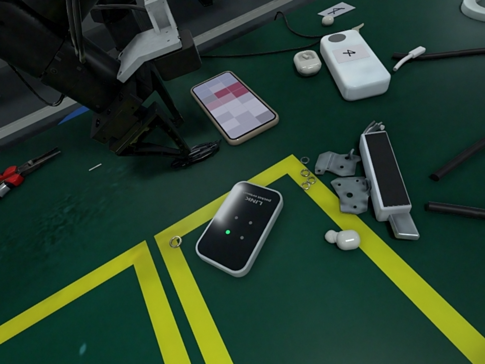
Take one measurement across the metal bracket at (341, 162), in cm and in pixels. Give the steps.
True span ≈ 4.8 cm
Edges: (315, 166), (357, 161)
Span in pixels = √((357 - 315)² + (166 - 161)²) = 42 px
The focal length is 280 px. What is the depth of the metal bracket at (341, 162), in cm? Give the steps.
Distance from the camera = focal length · true span / span in pixels = 280 · 4.8 / 42 = 32.0 cm
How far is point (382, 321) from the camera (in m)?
0.226
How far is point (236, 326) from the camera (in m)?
0.246
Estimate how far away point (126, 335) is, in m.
0.261
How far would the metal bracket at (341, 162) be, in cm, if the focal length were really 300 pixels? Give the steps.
Distance from the camera = focal length · true span / span in pixels = 300 · 4.8 / 42 = 34.3 cm
